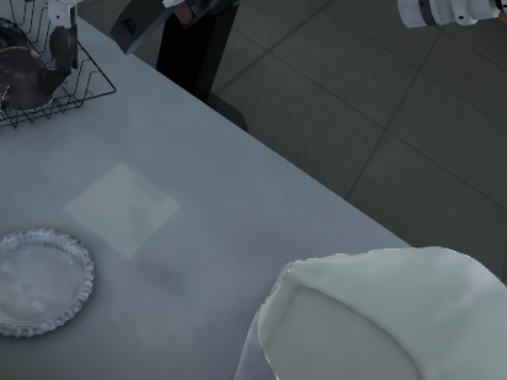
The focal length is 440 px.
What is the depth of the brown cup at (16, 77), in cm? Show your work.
Actual size ~ 10.3 cm
Edge pixels: (8, 48), (25, 110)
Apparent size = sqrt((25 - 8)**2 + (110 - 48)**2) = 64 px
Distance from the camera = focal length * actual size / apparent size = 440 * 10.3 / 64 = 70.8 cm
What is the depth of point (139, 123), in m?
0.855
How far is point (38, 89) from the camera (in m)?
0.732
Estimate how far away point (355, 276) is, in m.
0.623
